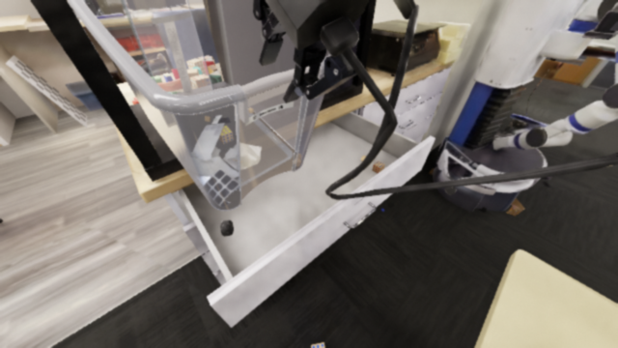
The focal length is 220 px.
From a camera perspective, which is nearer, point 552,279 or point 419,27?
point 552,279

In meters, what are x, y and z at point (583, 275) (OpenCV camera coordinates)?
(1.475, 0.542, 1.177)

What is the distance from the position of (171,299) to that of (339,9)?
142.6 cm

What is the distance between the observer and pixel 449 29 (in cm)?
111.9

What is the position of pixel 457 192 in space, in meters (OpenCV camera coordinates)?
(0.998, 0.127, 1.476)

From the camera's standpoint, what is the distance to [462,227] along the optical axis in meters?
1.403

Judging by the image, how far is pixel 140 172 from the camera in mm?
545

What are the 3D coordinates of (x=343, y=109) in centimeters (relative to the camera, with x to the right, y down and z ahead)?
(12.7, -23.8, 81.1)

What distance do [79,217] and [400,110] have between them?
2155 millimetres

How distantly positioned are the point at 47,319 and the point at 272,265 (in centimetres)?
142.8

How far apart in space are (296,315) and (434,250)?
0.858 meters

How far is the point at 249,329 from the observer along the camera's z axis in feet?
3.322

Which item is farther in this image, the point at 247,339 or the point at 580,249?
the point at 580,249

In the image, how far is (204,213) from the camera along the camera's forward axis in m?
0.642

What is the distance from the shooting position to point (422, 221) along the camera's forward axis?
143.8 cm

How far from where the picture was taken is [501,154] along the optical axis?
4.375 feet

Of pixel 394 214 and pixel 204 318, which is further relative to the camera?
pixel 394 214

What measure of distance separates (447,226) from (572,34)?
1072 millimetres

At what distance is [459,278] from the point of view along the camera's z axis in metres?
1.169

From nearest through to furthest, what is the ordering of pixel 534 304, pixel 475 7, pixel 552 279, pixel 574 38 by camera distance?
1. pixel 534 304
2. pixel 552 279
3. pixel 574 38
4. pixel 475 7

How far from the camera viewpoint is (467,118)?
4.286 ft

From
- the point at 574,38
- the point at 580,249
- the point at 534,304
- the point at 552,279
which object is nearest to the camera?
the point at 534,304

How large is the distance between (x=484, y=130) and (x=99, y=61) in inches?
63.62
